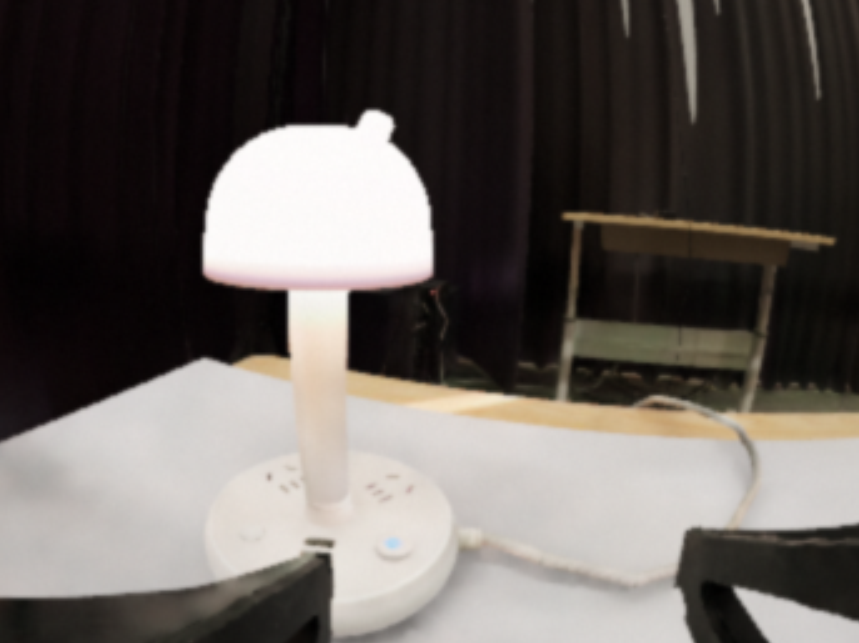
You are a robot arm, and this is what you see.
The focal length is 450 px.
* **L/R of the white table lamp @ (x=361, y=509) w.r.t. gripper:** left
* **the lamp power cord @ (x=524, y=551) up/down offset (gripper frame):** down: 6.0 centimetres
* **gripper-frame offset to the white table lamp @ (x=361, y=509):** left: 5.0 centimetres, down: 4.5 centimetres and forward: 11.4 centimetres
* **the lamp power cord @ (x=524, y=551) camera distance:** 17.0 centimetres
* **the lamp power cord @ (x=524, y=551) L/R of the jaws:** right
